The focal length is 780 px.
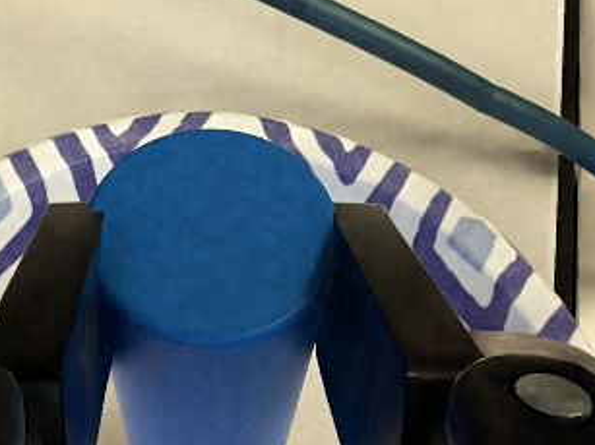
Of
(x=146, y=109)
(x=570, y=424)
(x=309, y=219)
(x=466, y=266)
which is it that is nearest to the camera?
(x=570, y=424)

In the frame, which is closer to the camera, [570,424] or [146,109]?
[570,424]

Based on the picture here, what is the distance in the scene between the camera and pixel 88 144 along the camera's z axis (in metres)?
0.17

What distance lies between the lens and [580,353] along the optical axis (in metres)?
0.07

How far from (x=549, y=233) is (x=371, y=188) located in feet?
0.21

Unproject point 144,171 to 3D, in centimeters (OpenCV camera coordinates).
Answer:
(-1.8, -0.6, 9.1)

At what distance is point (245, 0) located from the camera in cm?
25.2

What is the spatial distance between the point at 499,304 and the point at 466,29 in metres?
0.12

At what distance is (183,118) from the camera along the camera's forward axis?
0.570 feet

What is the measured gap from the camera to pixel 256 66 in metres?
0.24

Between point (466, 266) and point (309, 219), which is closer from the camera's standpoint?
point (309, 219)

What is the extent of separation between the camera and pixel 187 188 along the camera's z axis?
0.297 feet

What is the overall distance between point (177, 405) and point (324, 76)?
0.518ft

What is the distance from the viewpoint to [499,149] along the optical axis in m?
0.23

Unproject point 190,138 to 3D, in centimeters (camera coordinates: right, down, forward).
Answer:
(-1.3, -1.0, 9.5)

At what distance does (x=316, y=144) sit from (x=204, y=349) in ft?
0.33

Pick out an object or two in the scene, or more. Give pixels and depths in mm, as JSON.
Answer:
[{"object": "blue cylinder", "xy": [231, 326], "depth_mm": 82}]

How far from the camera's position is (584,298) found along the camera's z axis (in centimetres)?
27.0
